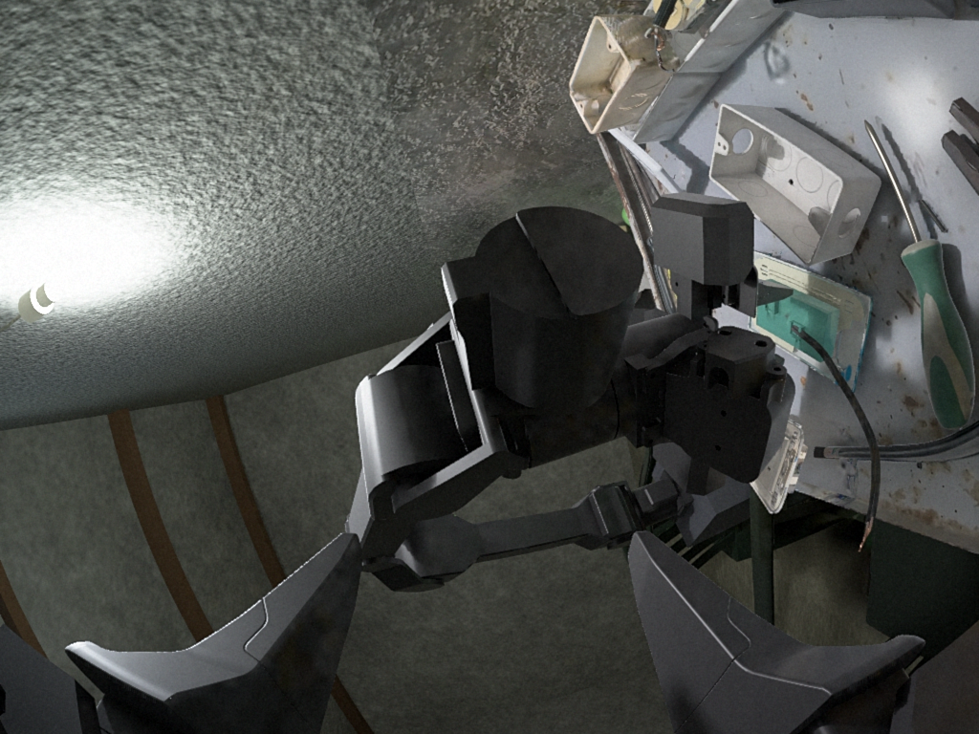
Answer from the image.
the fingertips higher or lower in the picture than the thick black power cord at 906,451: Lower.
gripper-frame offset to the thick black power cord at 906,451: 23.8 cm right; 1.5 cm down; 4.6 cm forward.
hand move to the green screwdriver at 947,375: 21.9 cm right; 4.0 cm up; 2.5 cm forward.
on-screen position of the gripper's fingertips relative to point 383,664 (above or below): Above.
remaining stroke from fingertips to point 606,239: 6.2 cm.
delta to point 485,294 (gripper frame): 0.3 cm left; 6.1 cm up; 4.5 cm forward.
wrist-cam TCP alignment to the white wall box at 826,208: 21.4 cm right; 11.2 cm up.
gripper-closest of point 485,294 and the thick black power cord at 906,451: Point 485,294.
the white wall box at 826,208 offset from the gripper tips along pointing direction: 13.6 cm.
